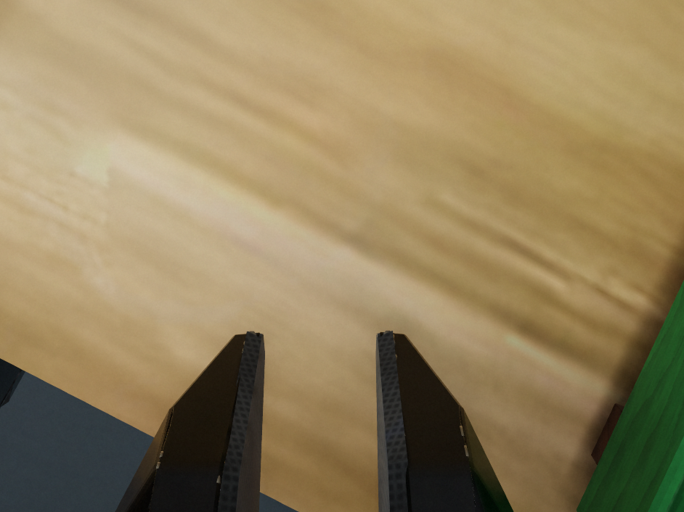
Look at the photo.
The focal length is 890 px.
### Would you say the surface at (665,328) is left or right of the gripper?
Right

### Is the surface at (275,468) at a distance of less than 4.4 cm from the tips of the gripper fingers?
No

### Along the approach direction, how far is the surface at (665,328) past the fingertips?
2.4 cm

